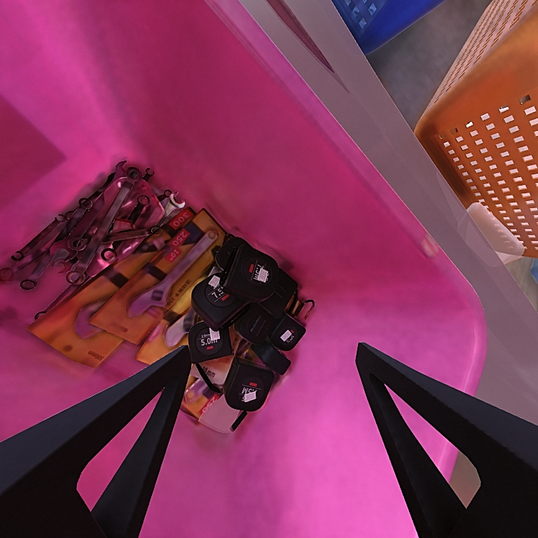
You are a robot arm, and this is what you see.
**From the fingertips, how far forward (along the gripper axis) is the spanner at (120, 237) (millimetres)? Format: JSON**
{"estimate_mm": 240}

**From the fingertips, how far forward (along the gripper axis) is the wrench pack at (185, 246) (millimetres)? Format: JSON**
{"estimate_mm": 270}

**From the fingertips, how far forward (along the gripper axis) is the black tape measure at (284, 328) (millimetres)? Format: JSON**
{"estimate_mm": 250}

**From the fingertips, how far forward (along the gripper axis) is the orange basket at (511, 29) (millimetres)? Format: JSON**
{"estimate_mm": 92}

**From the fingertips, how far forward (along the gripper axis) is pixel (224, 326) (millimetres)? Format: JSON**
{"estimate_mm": 186}

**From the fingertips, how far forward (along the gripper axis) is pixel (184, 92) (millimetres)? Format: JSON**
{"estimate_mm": 144}

